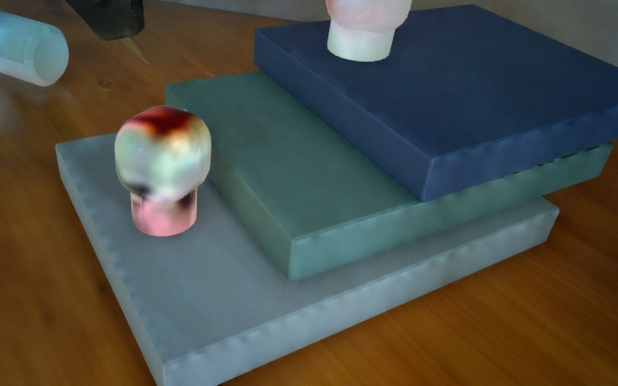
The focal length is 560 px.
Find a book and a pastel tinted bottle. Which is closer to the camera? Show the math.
Book: at (216, 312), depth ~ 22.9 cm
Pastel tinted bottle: at (42, 57), depth ~ 40.1 cm
Compare the depths: 22.9 < 40.1
Answer: book
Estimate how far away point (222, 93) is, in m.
0.33
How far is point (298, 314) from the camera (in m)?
0.23
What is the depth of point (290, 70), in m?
0.33
